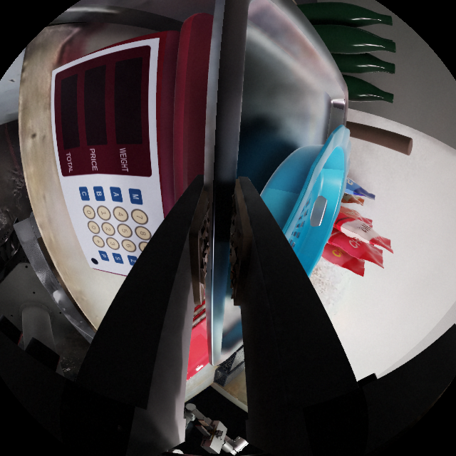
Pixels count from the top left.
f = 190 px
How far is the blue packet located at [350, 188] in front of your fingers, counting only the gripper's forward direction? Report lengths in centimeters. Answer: 27 cm
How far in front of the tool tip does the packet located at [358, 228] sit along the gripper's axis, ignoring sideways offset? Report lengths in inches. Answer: 9 in
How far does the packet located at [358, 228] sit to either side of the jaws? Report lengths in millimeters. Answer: right: 315 mm
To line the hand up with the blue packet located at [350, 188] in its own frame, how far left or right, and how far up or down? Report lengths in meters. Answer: right: 0.28 m, down: 0.07 m
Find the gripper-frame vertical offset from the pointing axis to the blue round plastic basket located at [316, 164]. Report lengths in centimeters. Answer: up: 2 cm
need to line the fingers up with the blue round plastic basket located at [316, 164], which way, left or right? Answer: right
